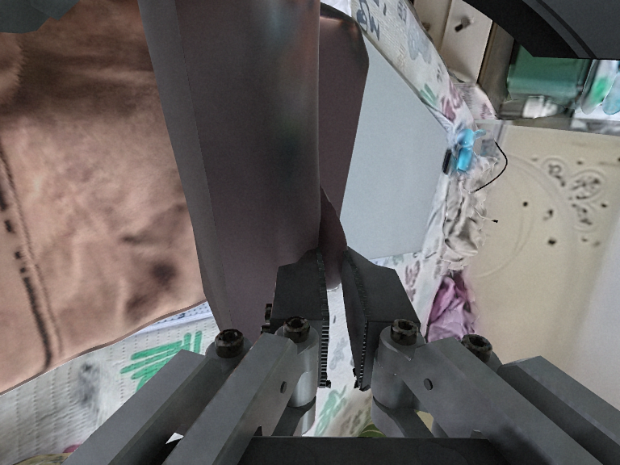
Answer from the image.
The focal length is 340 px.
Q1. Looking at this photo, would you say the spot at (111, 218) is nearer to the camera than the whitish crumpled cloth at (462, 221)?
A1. Yes

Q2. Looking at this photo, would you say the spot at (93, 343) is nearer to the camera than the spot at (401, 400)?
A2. No

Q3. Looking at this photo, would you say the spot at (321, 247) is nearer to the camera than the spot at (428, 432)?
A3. No

